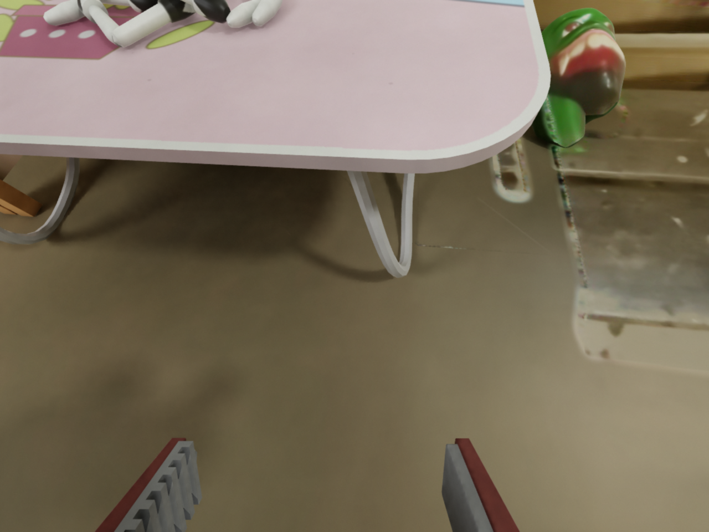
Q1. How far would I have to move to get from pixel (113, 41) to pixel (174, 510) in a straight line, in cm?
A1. approx 26 cm

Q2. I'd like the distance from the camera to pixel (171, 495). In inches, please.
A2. 3 in, roughly.

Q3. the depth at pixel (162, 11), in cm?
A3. 19 cm.

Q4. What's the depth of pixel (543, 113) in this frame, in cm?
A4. 38 cm, roughly.

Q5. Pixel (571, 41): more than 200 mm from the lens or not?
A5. Yes

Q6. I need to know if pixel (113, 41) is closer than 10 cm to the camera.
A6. No

